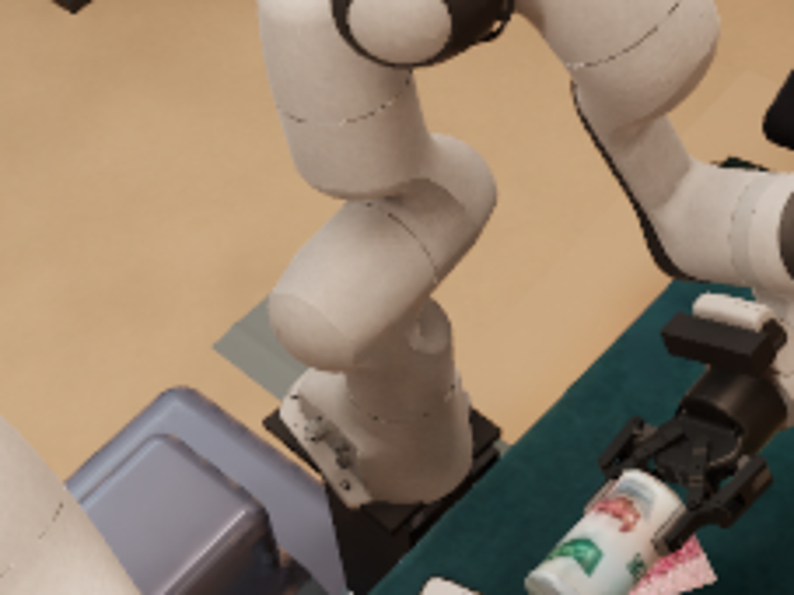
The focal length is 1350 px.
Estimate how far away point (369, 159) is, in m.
1.040
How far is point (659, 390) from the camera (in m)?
1.492
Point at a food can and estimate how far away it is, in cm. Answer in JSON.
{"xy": [610, 537], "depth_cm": 102.4}
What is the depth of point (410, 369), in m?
1.244
